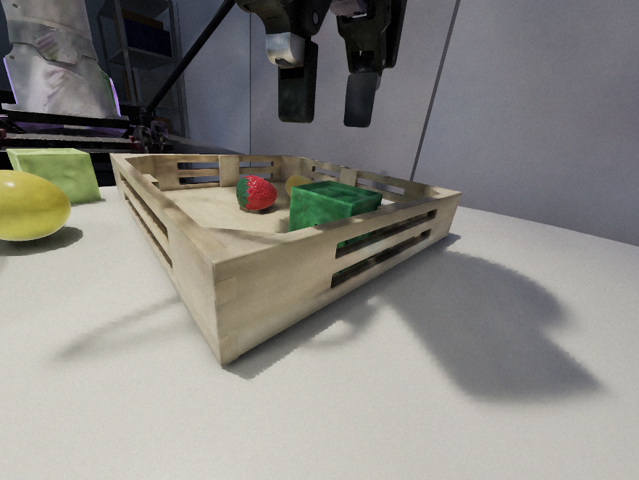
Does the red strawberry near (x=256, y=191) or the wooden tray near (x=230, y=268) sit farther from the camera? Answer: the red strawberry
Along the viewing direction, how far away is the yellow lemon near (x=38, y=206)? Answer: 16cm
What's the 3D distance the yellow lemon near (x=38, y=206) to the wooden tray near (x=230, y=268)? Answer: 18cm
